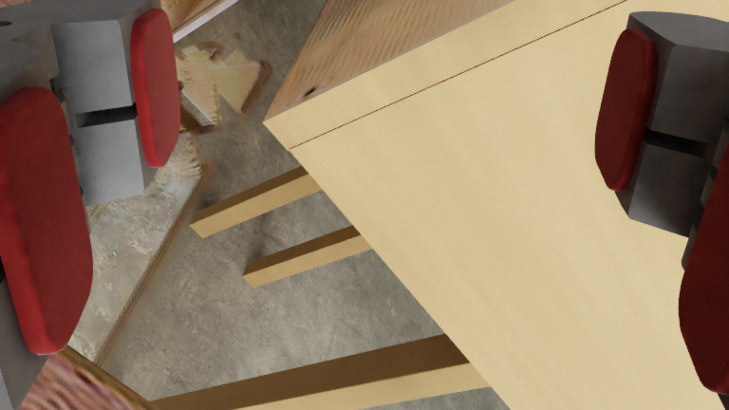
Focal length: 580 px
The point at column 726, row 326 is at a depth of 3 in.
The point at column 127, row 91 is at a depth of 4 in.
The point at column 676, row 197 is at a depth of 4 in.
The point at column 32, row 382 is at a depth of 3 in.
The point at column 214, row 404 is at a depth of 30 in.
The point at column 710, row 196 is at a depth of 3 in.
